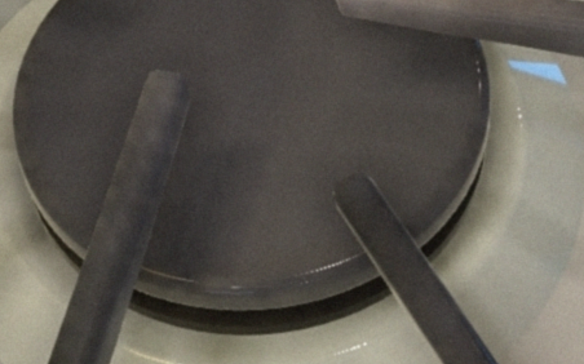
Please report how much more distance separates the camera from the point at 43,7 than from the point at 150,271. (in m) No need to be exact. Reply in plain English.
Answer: 0.06 metres more distance.
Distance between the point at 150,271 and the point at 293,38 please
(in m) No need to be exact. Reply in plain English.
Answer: approx 0.05 metres
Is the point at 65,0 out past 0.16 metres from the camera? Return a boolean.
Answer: True
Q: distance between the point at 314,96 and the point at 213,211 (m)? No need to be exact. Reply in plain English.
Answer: Around 0.03 metres.
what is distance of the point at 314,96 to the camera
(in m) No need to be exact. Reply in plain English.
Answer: It's about 0.38 metres away.
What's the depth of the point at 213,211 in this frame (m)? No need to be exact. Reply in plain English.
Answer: Somewhere near 0.37 metres.
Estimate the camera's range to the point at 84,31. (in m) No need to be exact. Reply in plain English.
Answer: Approximately 0.39 metres.
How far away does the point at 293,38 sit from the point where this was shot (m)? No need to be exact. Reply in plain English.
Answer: Around 0.39 metres.
